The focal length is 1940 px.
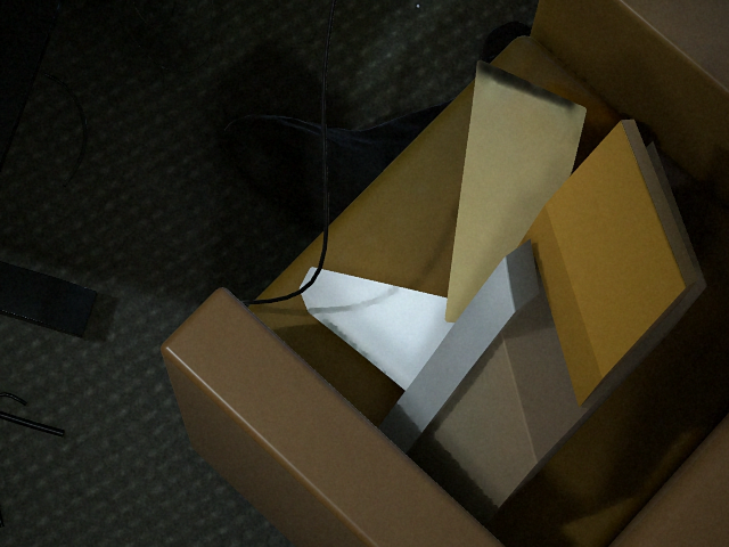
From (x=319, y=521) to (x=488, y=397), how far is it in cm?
25.0

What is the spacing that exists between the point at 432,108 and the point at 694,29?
2.461 feet

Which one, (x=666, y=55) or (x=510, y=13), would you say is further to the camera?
(x=510, y=13)

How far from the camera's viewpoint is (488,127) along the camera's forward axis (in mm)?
2321

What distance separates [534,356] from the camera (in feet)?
7.128

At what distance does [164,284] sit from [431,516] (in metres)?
0.898

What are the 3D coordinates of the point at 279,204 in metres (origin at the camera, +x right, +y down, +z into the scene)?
(-0.128, -0.104, 2.929)

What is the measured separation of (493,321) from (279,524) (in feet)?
2.003

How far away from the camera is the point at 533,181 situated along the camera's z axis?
7.559 feet

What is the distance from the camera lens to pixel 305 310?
2409 mm

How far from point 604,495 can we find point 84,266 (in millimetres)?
934

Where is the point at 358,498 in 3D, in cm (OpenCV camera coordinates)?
(-0.7, 24.5, 211.6)

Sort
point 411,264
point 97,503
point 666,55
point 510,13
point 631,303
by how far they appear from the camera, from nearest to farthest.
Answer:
point 631,303 < point 666,55 < point 411,264 < point 97,503 < point 510,13

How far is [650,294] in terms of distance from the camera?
6.969 ft

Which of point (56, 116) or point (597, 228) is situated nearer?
point (597, 228)

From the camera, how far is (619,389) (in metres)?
2.392

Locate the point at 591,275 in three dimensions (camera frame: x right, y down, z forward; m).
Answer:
(0.250, 0.002, 2.133)

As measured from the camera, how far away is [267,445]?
6.990ft

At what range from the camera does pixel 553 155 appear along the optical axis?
2313 mm

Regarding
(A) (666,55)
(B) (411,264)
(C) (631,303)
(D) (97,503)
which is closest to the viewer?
(C) (631,303)

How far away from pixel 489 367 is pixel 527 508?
0.822 ft

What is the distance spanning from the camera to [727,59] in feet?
7.393
